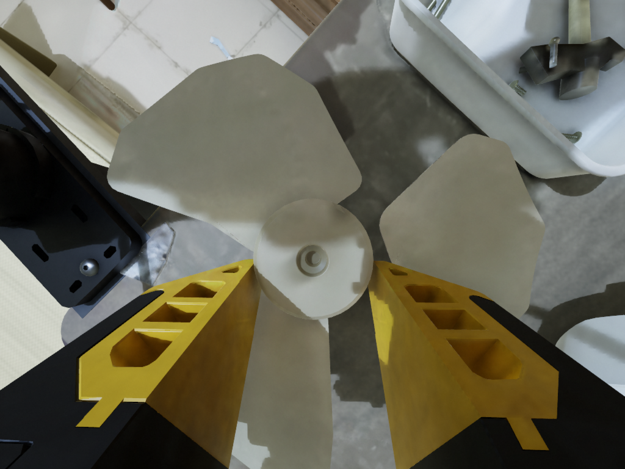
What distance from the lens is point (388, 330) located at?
74 mm

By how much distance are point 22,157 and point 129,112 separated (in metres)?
1.187

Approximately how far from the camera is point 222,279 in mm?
75

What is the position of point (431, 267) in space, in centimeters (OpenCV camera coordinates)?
(5.5, 1.5, 10.8)

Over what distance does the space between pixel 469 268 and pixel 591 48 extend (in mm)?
166

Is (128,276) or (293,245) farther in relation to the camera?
(128,276)

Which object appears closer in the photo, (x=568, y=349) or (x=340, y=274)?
(x=340, y=274)

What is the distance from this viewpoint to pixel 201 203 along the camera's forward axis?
8.9 cm

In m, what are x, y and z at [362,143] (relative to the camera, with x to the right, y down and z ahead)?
(0.036, -0.065, 0.165)

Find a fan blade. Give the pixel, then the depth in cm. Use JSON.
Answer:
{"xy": [261, 115], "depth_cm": 9.7}

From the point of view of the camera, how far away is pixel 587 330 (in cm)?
11.8

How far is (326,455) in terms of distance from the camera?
0.295ft

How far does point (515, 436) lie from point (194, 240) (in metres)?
0.181

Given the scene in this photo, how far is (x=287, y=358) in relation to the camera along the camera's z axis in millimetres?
95

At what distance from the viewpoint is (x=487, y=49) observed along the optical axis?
159 millimetres

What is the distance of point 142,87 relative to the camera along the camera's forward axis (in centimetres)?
102.7

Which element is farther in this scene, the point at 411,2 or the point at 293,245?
the point at 411,2

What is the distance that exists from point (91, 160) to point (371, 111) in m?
0.643
